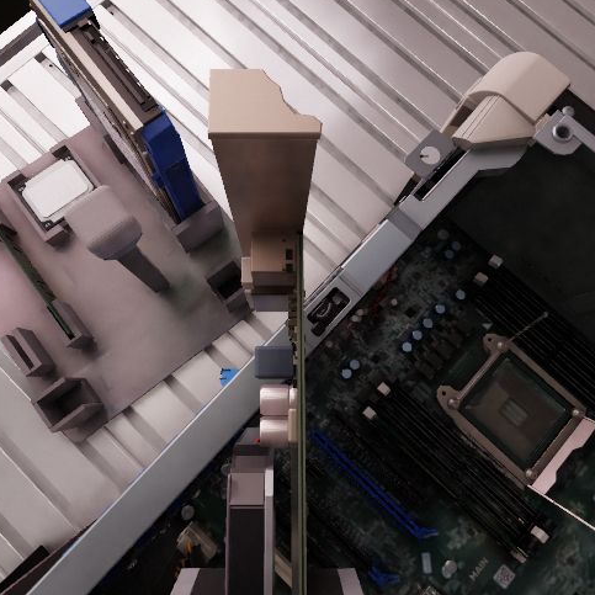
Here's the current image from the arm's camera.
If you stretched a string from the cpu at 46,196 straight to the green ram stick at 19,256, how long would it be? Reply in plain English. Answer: Taking depth into account, the cpu at 46,196 and the green ram stick at 19,256 are 2.2 in apart.
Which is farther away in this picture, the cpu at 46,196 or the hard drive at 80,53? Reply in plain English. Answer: Of the cpu at 46,196 and the hard drive at 80,53, the one farther from the camera is the cpu.
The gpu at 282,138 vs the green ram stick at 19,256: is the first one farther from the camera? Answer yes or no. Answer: No
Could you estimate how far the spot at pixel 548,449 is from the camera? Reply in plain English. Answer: From where the picture was taken, the spot at pixel 548,449 is about 13.4 in away.
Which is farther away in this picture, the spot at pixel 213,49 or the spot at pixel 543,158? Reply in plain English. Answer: Of the spot at pixel 213,49 and the spot at pixel 543,158, the more distant from the viewpoint is the spot at pixel 213,49.
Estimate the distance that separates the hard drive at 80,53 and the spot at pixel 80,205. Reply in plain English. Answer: Measured point to point, the hard drive at 80,53 and the spot at pixel 80,205 are 3.1 in apart.
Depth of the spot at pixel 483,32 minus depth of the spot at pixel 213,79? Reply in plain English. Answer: Relative to the camera, the spot at pixel 483,32 is deeper than the spot at pixel 213,79 by 14.2 in.
